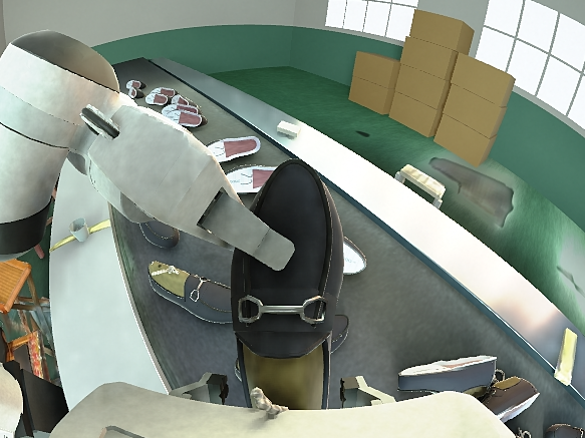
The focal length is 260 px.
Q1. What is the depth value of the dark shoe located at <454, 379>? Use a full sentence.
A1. From the lens, the dark shoe located at <454, 379> is about 331 mm away.

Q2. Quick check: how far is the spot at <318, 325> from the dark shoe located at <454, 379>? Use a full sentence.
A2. A string stretched from the spot at <318, 325> to the dark shoe located at <454, 379> would measure 395 mm.

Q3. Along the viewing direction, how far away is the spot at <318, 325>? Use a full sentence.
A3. In this image, the depth of the spot at <318, 325> is roughly 144 mm.

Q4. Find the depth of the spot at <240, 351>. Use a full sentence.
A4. In this image, the depth of the spot at <240, 351> is roughly 152 mm.

